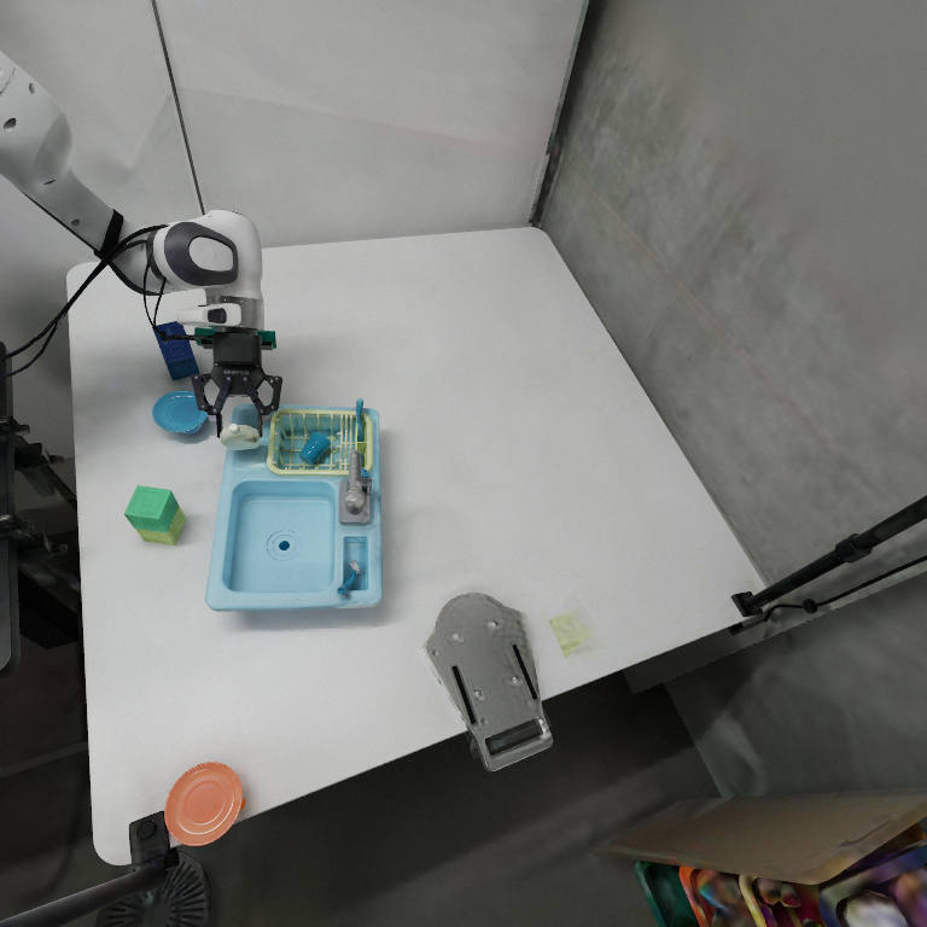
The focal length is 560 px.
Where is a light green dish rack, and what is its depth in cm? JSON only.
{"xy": [360, 447], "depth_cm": 106.1}
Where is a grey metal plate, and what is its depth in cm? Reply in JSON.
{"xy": [502, 688], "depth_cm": 93.7}
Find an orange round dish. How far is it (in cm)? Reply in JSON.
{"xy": [188, 805], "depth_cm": 76.4}
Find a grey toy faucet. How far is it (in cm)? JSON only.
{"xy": [356, 485], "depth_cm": 79.4}
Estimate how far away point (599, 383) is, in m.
1.377
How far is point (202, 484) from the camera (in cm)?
105.8
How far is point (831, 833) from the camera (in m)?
0.889
